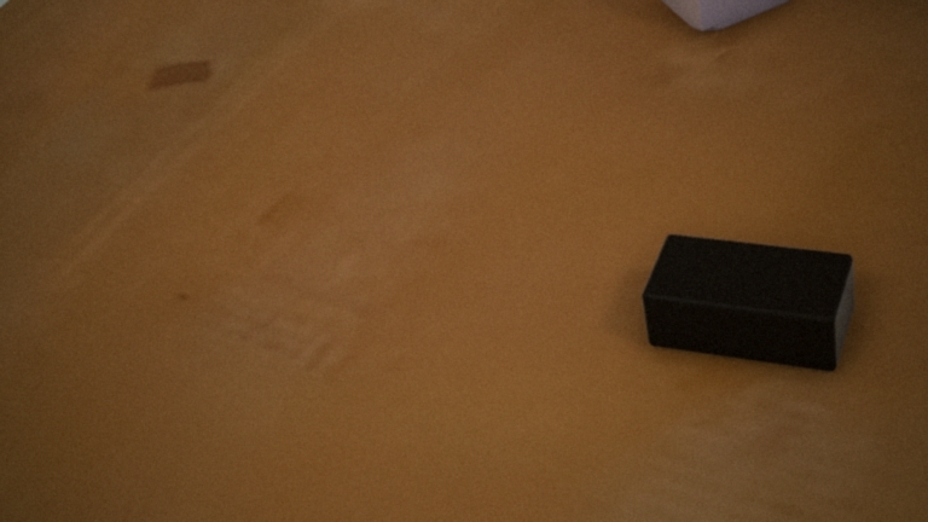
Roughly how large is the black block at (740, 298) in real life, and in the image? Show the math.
Real size ≈ 5.3 cm
Edge pixels: (645, 285), (851, 314)
Apparent size = √((851 - 645)² + (314 - 285)²) = 208 px
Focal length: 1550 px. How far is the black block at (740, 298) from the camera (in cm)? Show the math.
Distance from the camera = focal length × real size / apparent size = 1550 × 5.3 / 208 = 39.5 cm
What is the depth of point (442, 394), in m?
0.419
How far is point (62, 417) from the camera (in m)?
0.440
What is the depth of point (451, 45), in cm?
54.8
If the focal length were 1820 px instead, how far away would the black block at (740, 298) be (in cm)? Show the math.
Distance from the camera = focal length × real size / apparent size = 1820 × 5.3 / 208 = 46.4 cm
